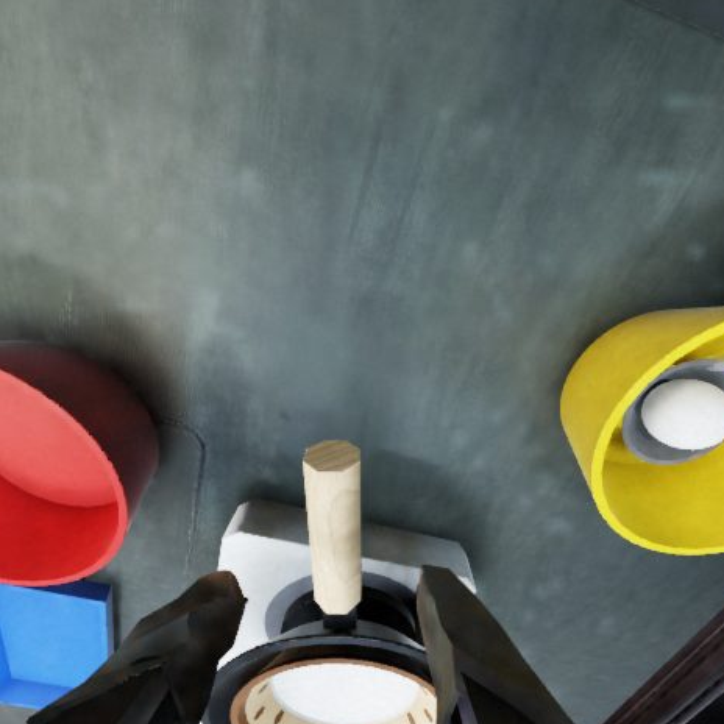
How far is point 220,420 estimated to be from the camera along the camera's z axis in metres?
0.168

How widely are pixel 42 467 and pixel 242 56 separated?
20.1 cm

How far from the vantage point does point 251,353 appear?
156 mm

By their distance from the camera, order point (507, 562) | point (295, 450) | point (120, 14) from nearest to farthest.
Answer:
point (120, 14), point (295, 450), point (507, 562)

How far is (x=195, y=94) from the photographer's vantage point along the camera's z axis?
0.127 metres

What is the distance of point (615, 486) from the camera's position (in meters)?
0.146

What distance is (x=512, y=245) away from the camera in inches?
5.41

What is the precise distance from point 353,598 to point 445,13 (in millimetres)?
195

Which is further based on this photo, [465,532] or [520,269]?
[465,532]

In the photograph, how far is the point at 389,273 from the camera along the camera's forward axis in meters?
0.143

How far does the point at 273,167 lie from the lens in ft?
0.436

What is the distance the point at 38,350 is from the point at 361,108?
0.153 m

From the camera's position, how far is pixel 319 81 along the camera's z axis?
124 millimetres

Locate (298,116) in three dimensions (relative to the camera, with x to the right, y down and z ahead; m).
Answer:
(-0.021, -0.083, 0.127)

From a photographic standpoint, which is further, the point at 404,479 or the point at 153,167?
the point at 404,479

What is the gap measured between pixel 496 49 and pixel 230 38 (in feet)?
0.281

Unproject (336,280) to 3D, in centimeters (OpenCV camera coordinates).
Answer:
(-1.0, -3.2, 14.5)
